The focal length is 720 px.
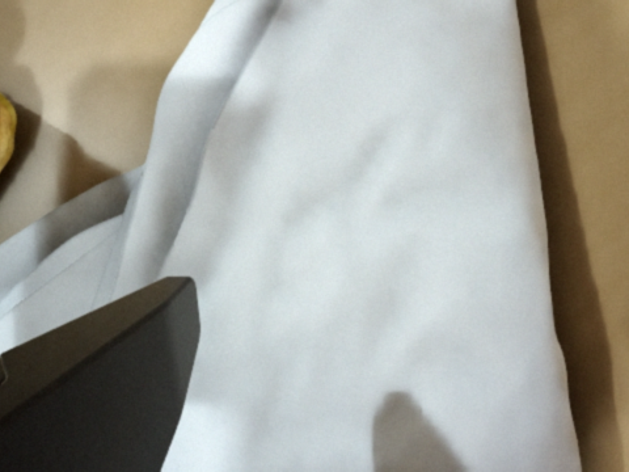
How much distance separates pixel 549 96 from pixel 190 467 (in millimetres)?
117

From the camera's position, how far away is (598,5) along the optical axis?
0.568 feet

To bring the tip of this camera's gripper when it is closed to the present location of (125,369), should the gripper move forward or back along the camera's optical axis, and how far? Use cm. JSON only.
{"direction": "back", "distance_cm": 2.5}

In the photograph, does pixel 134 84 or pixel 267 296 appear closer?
pixel 267 296

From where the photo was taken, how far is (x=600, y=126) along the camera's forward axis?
0.17 metres

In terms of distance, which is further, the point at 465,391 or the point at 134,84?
the point at 134,84

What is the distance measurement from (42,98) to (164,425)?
0.13m

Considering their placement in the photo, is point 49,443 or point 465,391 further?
point 465,391

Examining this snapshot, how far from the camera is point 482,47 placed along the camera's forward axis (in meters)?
0.16

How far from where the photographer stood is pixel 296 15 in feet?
0.54

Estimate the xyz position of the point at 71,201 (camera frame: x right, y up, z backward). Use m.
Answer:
(-0.060, 0.009, -0.183)

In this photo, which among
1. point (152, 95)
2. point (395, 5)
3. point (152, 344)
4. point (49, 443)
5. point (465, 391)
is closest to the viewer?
point (49, 443)

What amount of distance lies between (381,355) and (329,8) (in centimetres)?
7.8

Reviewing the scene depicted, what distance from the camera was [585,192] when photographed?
0.16 meters

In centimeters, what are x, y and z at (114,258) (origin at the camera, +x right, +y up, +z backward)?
(-4.6, -0.5, -16.9)

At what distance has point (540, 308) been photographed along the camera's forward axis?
13.7cm

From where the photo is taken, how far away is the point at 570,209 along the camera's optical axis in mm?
162

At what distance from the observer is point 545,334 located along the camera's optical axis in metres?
0.14

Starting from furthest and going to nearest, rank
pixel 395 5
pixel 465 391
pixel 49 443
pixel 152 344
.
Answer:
pixel 395 5 > pixel 465 391 > pixel 152 344 > pixel 49 443

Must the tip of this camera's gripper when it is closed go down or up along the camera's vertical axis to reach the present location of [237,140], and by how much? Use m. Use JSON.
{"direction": "up", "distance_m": 0.032}

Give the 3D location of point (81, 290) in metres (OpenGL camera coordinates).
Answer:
(-0.054, -0.013, -0.171)

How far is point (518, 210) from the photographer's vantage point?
0.14m

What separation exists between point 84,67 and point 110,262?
0.06 metres

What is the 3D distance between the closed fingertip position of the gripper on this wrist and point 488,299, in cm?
3.2

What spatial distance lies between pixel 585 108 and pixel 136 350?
0.408 feet

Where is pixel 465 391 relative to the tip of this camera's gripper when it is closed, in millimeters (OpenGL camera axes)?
(11, -18, -25)

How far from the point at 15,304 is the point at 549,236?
12.6 centimetres
